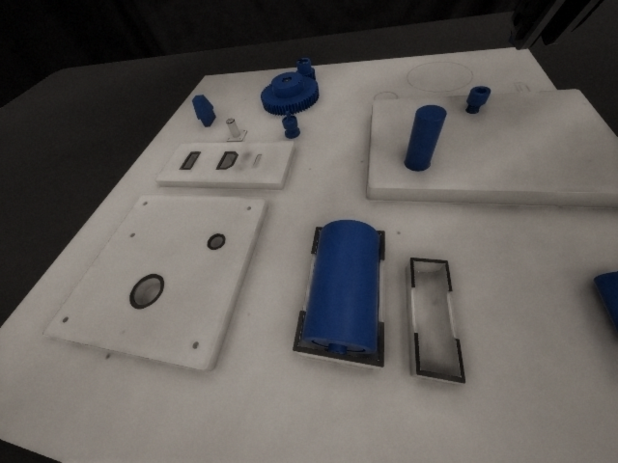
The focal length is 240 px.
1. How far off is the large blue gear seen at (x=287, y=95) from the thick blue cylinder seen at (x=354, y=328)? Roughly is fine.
9 inches
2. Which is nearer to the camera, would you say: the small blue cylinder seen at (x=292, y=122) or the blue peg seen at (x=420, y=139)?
the blue peg
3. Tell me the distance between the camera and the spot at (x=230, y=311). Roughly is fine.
5 inches
